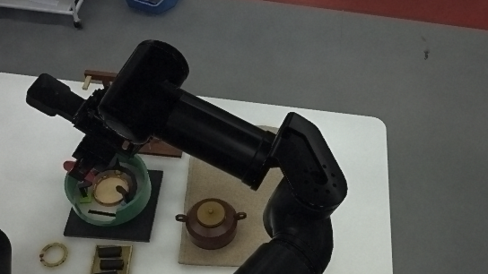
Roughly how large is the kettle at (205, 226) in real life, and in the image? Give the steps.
Real size ≈ 12.0 cm
Opposite edges: (189, 238), (234, 207)
Size in pixels = √((234 - 189)² + (238 - 207)²) = 55 px
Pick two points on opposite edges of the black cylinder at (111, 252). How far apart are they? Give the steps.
Real size ≈ 5.0 cm
Opposite edges: (98, 252), (121, 252)
Size in pixels = 121 - 98 = 23 px
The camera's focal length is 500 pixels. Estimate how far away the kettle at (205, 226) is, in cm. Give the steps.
Depth = focal length · real size / size in pixels = 500 · 12.0 / 55 = 109.1 cm
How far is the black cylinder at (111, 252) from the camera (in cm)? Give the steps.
Depth = focal length · real size / size in pixels = 500 · 5.0 / 23 = 108.7 cm
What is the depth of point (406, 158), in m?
2.335
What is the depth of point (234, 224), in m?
1.114
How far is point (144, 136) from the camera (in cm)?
63.7
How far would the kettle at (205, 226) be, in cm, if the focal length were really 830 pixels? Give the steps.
Depth = focal length · real size / size in pixels = 830 · 12.0 / 55 = 181.1 cm
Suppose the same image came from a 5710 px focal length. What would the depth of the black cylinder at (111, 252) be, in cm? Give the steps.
Depth = focal length · real size / size in pixels = 5710 · 5.0 / 23 = 1241.3 cm
